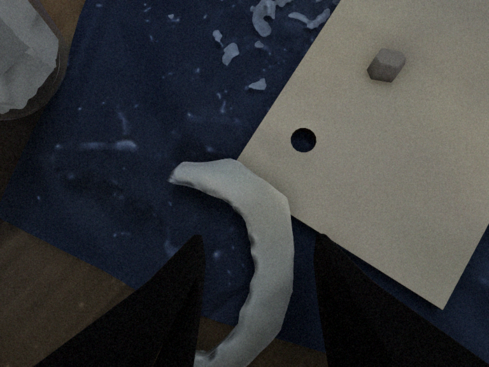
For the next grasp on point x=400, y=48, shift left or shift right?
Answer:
That's right.
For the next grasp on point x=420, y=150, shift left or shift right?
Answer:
That's right.
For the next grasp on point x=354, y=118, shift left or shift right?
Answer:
That's right.
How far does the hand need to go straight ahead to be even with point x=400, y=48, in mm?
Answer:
Point x=400, y=48: 69 millimetres.
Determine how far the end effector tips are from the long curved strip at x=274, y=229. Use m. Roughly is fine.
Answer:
0.01 metres away.
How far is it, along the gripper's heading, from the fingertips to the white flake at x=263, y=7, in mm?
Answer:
86 millimetres more.
